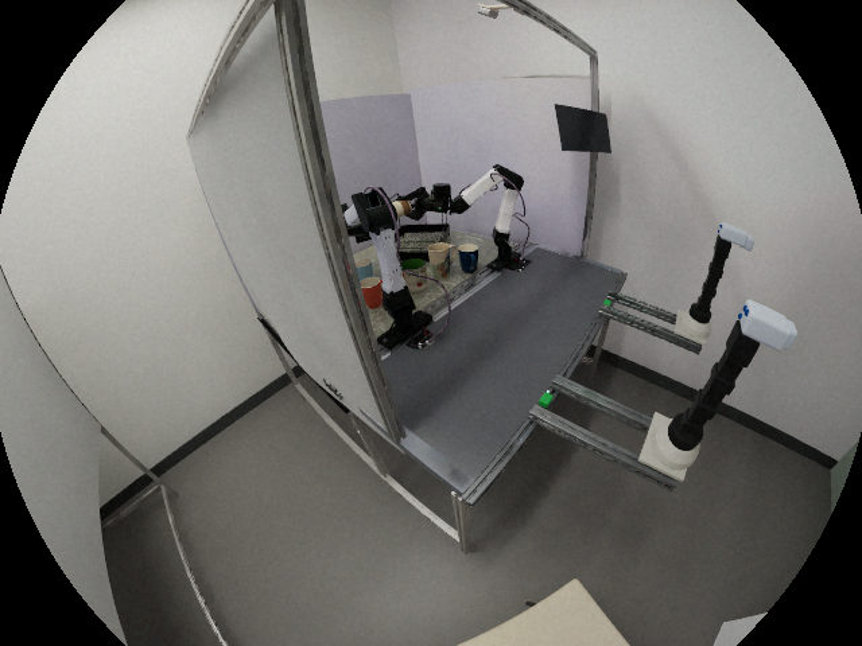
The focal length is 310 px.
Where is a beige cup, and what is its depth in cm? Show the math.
Position in the image: (438, 263)
Opposite edges: (441, 242), (441, 279)
Size in pixels = 279 − 242 = 37 px
Actual size ≈ 16.0 cm
Depth = focal length × actual size / size in pixels = 310 × 16.0 / 37 = 134.1 cm
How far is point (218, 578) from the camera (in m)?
0.851
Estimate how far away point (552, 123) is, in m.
1.080
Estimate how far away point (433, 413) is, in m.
0.740
